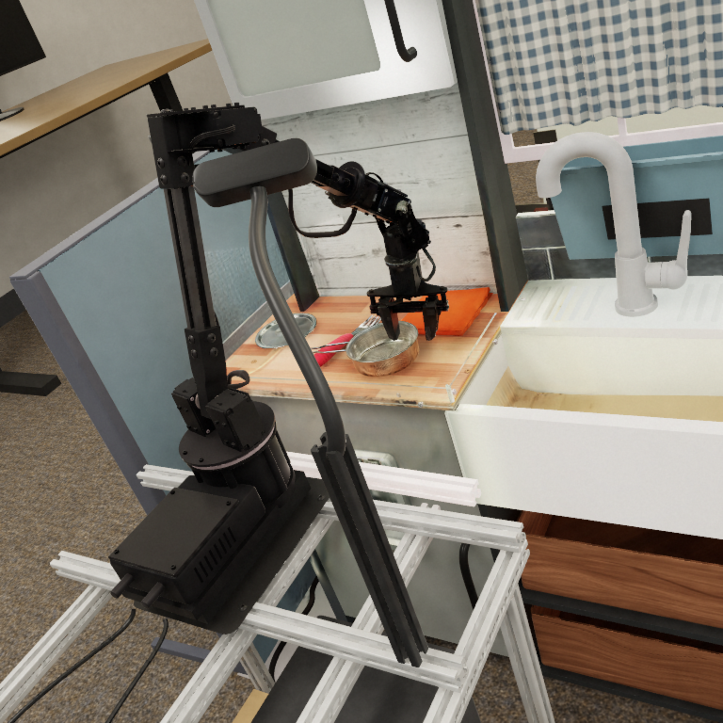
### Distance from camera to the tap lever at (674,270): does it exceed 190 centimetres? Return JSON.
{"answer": false}

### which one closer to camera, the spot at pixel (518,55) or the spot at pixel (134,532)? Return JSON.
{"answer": "spot at pixel (134,532)"}

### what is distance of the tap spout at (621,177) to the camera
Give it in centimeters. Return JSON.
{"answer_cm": 82.8}

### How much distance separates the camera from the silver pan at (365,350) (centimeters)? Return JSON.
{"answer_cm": 101.6}

